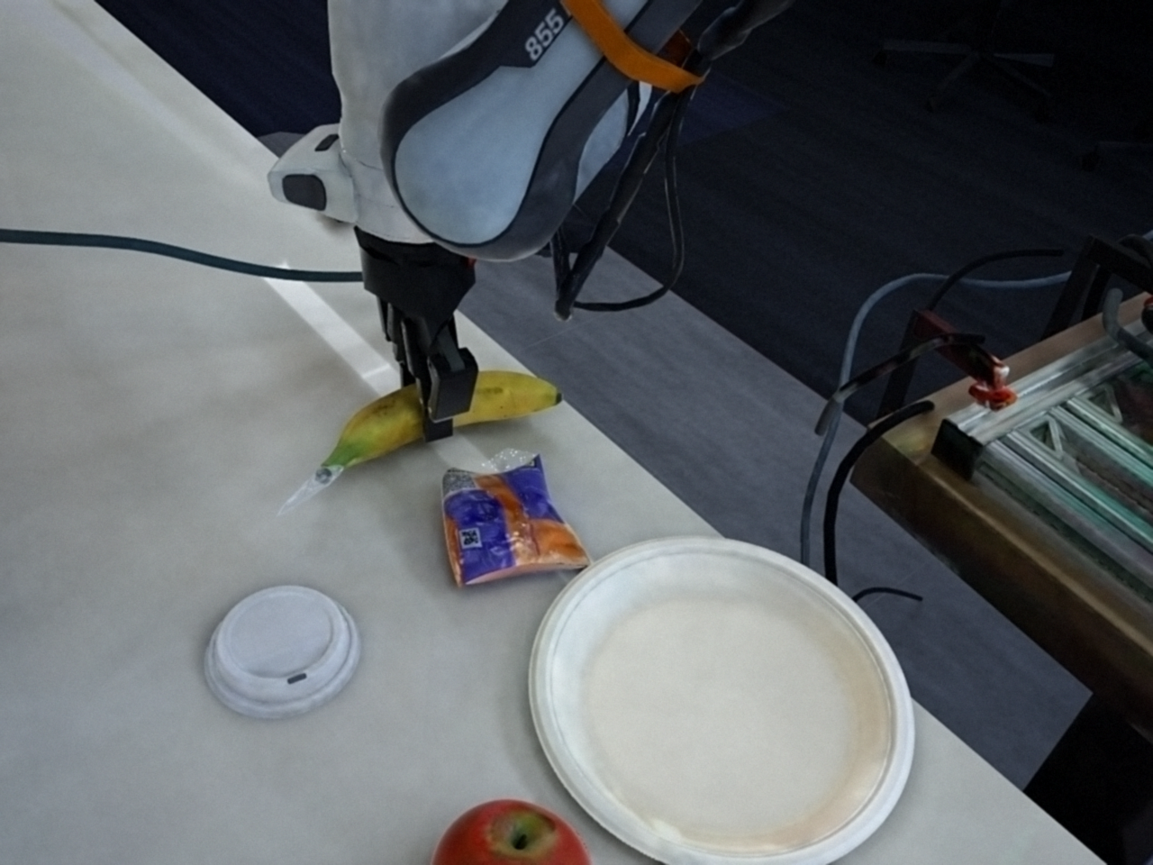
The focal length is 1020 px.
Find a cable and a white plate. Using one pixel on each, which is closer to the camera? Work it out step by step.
Cable: pixel (866, 307), depth ≈ 108.3 cm
White plate: pixel (709, 678), depth ≈ 63.0 cm
Compare the depths: 63.0 < 108.3
Answer: white plate
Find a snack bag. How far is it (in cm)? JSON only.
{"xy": [507, 538], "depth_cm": 65.8}
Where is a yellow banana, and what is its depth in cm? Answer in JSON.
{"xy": [400, 420], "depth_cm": 73.1}
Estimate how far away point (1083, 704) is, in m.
1.679
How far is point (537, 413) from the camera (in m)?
0.803
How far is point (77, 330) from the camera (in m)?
0.838
